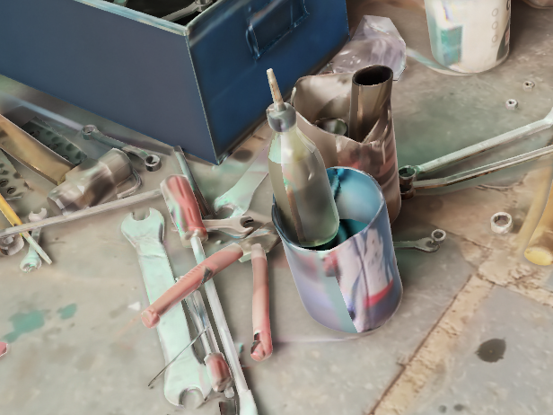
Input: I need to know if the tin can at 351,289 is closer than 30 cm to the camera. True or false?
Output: false
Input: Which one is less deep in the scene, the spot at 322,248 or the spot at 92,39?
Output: That's the spot at 322,248.
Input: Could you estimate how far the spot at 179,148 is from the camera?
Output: I'd estimate 105.4 cm.
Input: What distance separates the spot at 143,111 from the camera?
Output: The camera is 106.6 cm from the spot at 143,111.
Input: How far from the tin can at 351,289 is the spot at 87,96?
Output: 50.0 cm or so.
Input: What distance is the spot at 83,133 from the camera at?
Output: 110.0 cm.
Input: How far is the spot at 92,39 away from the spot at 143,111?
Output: About 9.9 cm apart.
